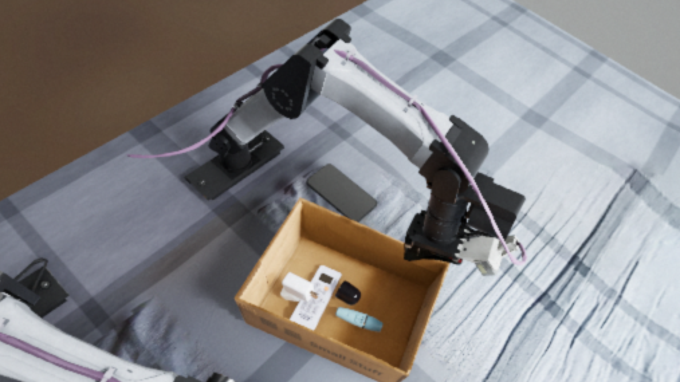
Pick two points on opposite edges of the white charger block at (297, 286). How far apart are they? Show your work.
True span ≈ 6.7 cm
Endpoints: (283, 279), (317, 296)
Apparent span = sqrt((317 - 283)^2 + (296 - 279)^2) = 38 px
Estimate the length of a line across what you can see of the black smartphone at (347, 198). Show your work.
True span ≈ 15.2 cm
Endpoints: (316, 172), (367, 214)
Apparent span = sqrt((367 - 316)^2 + (214 - 172)^2) = 66 px
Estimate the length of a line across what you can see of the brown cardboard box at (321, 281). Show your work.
True span ≈ 31.0 cm
Endpoints: (261, 255), (426, 327)
Apparent span = sqrt((426 - 261)^2 + (327 - 255)^2) = 180 px
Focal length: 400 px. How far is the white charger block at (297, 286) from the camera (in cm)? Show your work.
Depth = focal length * true span / apparent span = 400 * 6.7 / 38 = 70.5 cm
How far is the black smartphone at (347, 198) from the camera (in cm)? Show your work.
Depth = focal length * true span / apparent span = 400 * 15.2 / 66 = 92.1 cm
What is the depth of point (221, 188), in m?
0.839
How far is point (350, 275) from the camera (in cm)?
80.0
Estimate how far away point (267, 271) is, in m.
0.731
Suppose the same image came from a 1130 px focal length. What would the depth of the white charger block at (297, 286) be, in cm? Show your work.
Depth = focal length * true span / apparent span = 1130 * 6.7 / 38 = 199.2 cm
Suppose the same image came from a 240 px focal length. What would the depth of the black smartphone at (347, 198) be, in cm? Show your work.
Depth = focal length * true span / apparent span = 240 * 15.2 / 66 = 55.3 cm
